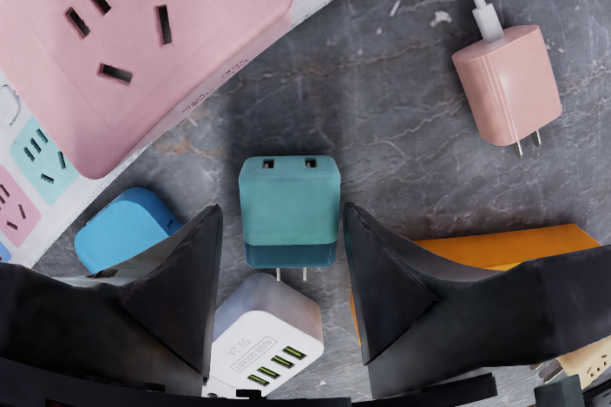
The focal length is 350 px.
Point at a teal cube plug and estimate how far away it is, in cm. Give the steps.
Position in the image: (285, 212)
Edge pixels: (288, 156), (291, 267)
Apparent size = sqrt((291 - 288)^2 + (267 - 156)^2) = 111 px
Real size: about 4.8 cm
Distance = focal length * real size / apparent size = 350 * 4.8 / 111 = 15.1 cm
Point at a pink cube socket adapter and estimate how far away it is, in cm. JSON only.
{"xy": [146, 18], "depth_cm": 5.7}
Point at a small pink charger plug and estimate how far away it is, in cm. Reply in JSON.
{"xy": [501, 74], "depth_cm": 12.1}
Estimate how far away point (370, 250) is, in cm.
10.6
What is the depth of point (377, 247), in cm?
9.7
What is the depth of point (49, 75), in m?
0.06
